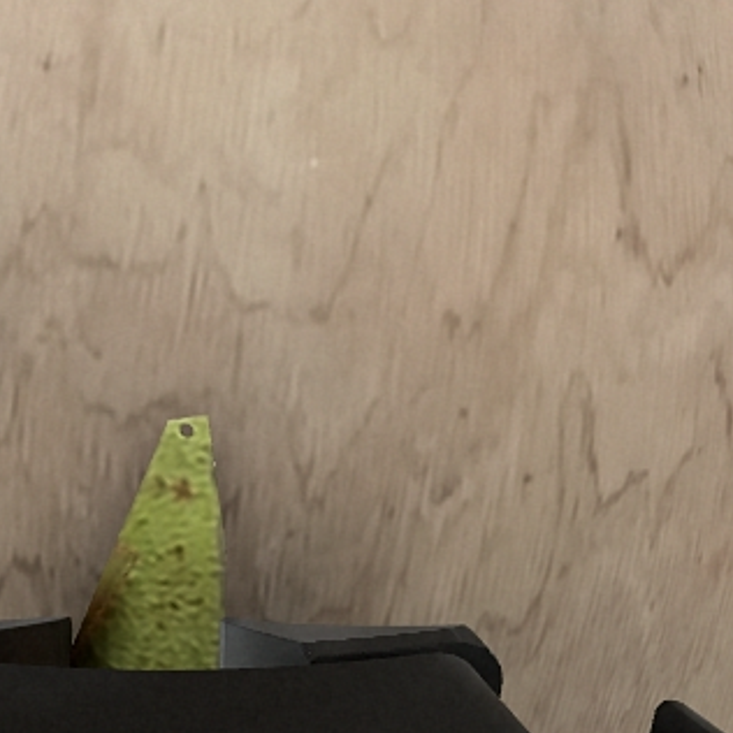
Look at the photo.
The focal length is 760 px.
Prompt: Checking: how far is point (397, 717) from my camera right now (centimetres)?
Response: 5.9 cm

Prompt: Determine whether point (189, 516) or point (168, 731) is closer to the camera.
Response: Point (168, 731)

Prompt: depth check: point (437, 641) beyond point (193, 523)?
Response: No

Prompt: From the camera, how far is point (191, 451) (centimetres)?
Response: 13.0 cm

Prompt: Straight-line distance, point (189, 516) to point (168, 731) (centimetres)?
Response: 7.5 cm

